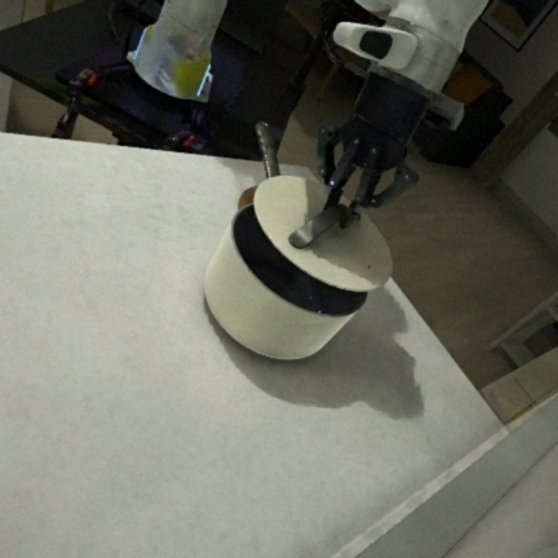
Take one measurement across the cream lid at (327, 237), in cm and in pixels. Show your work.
Real size ≈ 19.8 cm
Edge pixels: (259, 186), (386, 281)
Apparent size = √((386 − 259)² + (281 − 186)²) = 159 px
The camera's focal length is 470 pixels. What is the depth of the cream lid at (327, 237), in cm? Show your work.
Distance from the camera = focal length × real size ÷ apparent size = 470 × 19.8 ÷ 159 = 58.5 cm
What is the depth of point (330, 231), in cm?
59.9
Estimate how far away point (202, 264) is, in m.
0.658
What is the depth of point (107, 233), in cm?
60.6
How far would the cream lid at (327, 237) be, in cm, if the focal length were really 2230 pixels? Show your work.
Distance from the camera = focal length × real size ÷ apparent size = 2230 × 19.8 ÷ 159 = 277.7 cm
